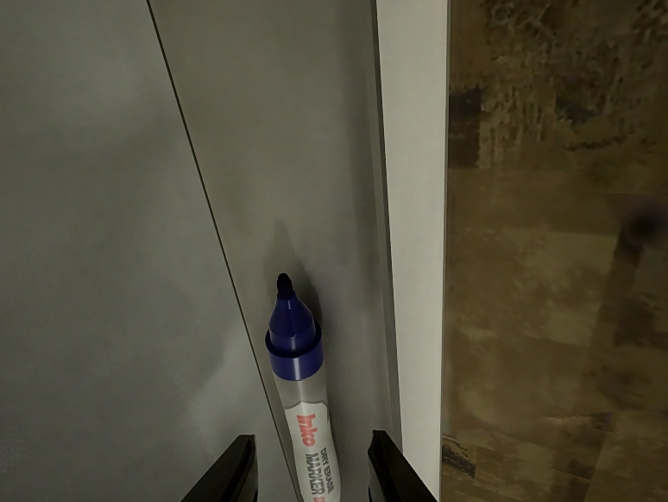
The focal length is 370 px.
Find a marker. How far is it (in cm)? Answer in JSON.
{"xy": [295, 330], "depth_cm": 10.4}
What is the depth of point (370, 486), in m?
0.082
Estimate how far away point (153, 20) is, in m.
0.091
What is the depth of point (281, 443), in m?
0.168
